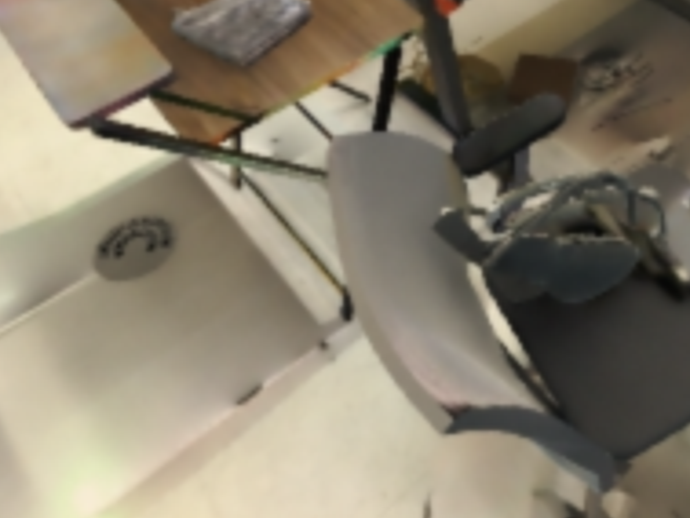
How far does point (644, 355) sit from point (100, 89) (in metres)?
0.870

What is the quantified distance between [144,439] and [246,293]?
391 mm

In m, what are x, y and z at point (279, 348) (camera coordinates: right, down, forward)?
(-0.124, 0.221, 1.628)

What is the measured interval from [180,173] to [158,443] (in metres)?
0.817

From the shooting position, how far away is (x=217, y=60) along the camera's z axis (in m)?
1.126

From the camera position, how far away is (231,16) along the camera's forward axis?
44.91 inches

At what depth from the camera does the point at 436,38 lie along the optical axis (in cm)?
146.3

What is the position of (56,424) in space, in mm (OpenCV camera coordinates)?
(-591, 377, 1715)

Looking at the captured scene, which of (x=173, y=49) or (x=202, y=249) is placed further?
(x=202, y=249)

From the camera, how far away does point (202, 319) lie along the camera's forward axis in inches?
68.69

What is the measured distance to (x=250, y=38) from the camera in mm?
1096

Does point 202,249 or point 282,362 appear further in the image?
point 202,249

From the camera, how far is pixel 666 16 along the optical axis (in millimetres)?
1821

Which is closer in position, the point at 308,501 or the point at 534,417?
the point at 534,417

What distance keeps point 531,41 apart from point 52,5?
1.416 m

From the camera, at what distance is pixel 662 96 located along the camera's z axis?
1.647m

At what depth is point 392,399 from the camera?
145.7 cm

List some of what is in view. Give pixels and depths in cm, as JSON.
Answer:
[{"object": "grey cloth", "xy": [242, 16], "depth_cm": 113.3}]
